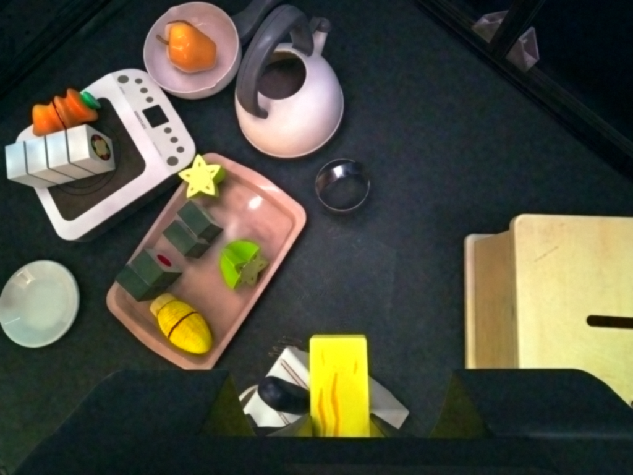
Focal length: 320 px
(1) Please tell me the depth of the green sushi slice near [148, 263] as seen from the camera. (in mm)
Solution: 331 mm
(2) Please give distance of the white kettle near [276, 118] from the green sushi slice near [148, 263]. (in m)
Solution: 0.20 m
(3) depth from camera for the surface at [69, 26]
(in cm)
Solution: 43 cm
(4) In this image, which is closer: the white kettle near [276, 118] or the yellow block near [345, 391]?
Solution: the yellow block
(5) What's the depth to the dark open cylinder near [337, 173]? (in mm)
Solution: 292 mm
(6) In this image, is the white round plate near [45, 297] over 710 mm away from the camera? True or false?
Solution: false
